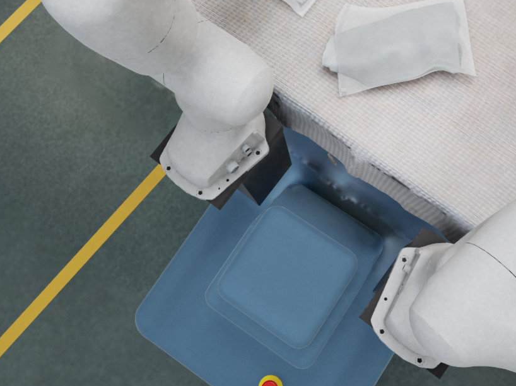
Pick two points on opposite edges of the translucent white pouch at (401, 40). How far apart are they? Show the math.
True size ≈ 26.2 cm
Edges: (336, 50), (468, 30)
Size in pixels = √((468 - 336)² + (50 - 30)²) = 134 px
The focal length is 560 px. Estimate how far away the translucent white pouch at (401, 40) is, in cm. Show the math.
Distance = focal length × true size / size in pixels = 560 × 26.2 / 134 = 109.5 cm
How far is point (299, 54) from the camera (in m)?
1.156
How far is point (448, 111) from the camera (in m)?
1.112
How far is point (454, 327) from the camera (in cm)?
63.7
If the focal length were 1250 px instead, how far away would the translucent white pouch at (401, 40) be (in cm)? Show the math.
Distance = focal length × true size / size in pixels = 1250 × 26.2 / 134 = 244.4 cm
